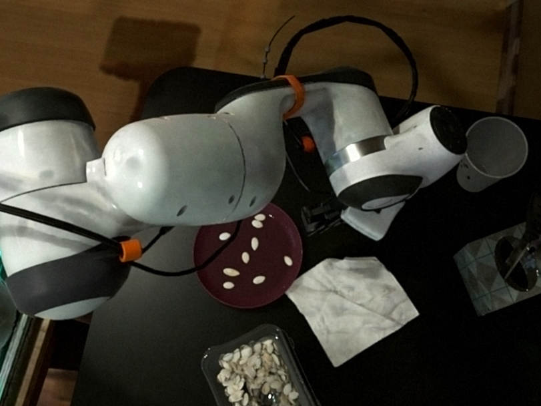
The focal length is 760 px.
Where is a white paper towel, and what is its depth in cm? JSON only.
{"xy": [355, 289], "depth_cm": 127.4}
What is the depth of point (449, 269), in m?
1.291
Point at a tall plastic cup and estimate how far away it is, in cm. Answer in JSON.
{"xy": [494, 139], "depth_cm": 125.4}
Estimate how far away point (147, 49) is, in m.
2.186
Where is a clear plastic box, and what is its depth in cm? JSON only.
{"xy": [247, 338], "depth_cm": 119.5}
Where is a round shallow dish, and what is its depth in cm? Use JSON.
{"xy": [281, 242], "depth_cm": 130.6}
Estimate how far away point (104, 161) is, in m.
0.686
